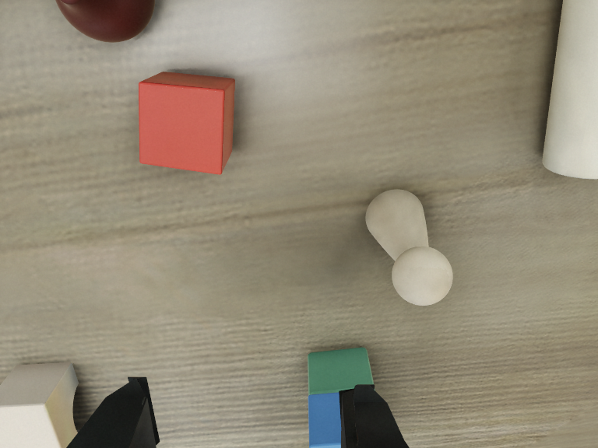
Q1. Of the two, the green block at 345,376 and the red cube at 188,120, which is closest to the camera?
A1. The red cube

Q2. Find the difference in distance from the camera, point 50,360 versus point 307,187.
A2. 1.5 in

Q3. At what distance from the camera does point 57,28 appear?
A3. 6.9 in

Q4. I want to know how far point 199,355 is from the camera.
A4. 9.4 in

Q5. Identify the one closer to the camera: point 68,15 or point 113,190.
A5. Point 68,15

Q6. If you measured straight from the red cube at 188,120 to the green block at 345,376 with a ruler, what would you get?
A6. 5.3 in

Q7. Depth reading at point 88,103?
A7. 7.4 in

